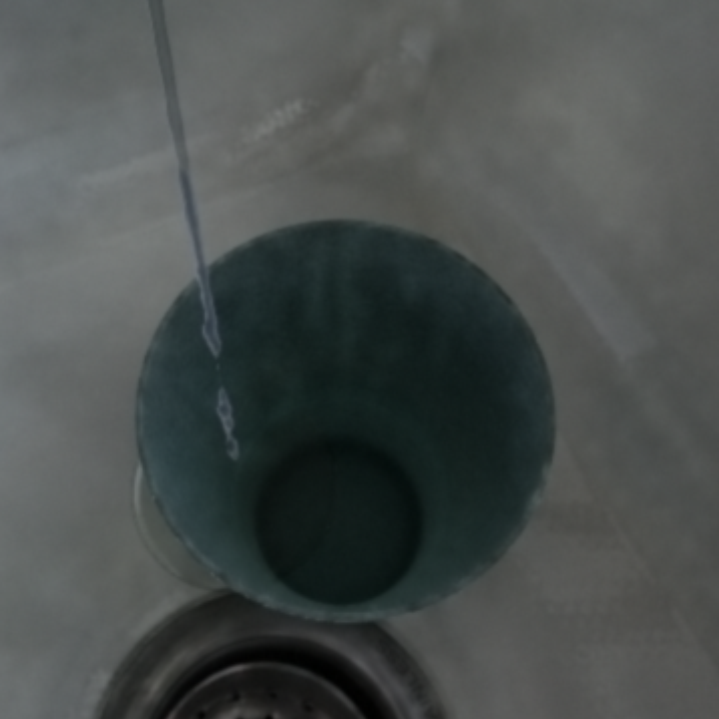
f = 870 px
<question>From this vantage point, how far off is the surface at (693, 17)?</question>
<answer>9.8 inches, roughly.</answer>
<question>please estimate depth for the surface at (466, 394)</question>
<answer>9.2 inches, roughly.</answer>
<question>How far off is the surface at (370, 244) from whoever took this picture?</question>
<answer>I'd estimate 8.2 inches.</answer>
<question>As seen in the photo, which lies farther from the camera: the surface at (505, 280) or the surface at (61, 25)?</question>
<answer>The farther one is the surface at (505, 280).</answer>
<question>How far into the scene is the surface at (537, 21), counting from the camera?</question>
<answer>The depth is 12.0 inches.</answer>
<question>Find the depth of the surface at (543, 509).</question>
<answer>Depth: 12.2 inches.</answer>
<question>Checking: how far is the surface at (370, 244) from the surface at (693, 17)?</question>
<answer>Somewhere around 4.8 inches.</answer>
